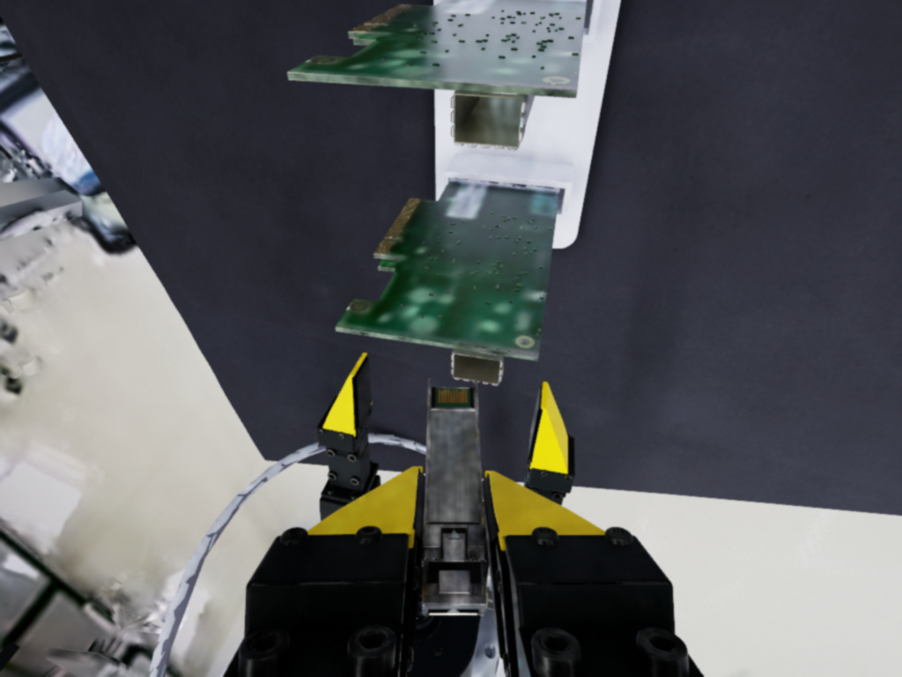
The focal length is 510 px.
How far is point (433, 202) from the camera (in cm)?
22.7
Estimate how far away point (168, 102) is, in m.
0.286
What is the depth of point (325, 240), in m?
0.323
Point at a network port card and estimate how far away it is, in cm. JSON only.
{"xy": [491, 33], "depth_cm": 14.4}
